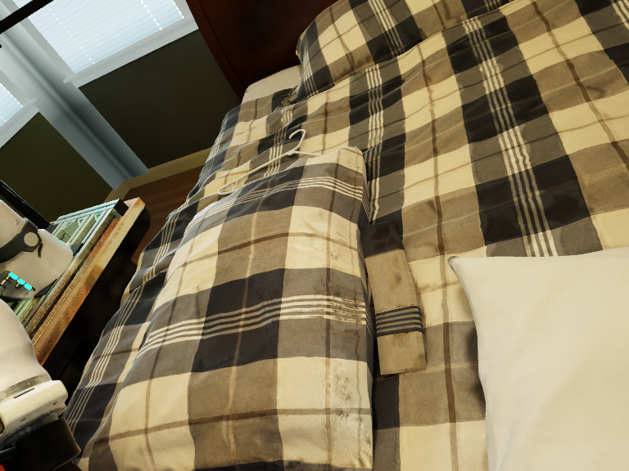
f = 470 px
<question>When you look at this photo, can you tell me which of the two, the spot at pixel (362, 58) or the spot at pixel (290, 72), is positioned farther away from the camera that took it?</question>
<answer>spot at pixel (290, 72)</answer>
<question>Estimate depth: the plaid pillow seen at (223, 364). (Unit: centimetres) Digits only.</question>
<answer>72</answer>
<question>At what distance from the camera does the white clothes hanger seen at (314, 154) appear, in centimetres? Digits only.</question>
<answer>127</answer>
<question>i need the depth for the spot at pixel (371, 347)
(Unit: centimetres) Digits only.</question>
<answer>73</answer>
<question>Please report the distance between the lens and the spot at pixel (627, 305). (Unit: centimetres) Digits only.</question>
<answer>53</answer>
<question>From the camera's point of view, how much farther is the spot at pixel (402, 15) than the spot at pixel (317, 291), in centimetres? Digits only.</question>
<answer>73</answer>
